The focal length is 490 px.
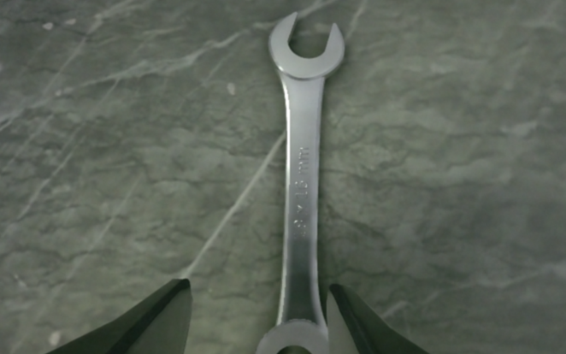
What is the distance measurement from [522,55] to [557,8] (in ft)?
0.111

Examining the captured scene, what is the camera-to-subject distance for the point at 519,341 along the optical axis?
8.05 inches

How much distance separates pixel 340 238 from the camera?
21.6 cm

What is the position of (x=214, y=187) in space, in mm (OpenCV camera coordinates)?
(-31, 5, 222)

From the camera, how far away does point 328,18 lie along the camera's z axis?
24.4 cm

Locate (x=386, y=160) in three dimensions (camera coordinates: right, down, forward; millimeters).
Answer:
(47, -8, 225)

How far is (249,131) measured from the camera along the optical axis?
0.750 ft

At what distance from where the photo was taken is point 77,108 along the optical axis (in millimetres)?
231

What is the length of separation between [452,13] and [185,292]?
0.192m

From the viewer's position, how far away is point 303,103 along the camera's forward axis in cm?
22.6

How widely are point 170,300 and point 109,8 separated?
0.176m

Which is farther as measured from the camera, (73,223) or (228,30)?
(228,30)

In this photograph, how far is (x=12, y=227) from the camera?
0.712 feet

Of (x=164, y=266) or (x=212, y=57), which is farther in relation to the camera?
(x=212, y=57)

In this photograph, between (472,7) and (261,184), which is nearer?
(261,184)

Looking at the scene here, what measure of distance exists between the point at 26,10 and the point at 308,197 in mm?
164

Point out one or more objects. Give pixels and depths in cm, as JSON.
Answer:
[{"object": "silver wrench", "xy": [307, 317], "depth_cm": 20.2}]

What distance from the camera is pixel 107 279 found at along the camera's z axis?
0.211 meters
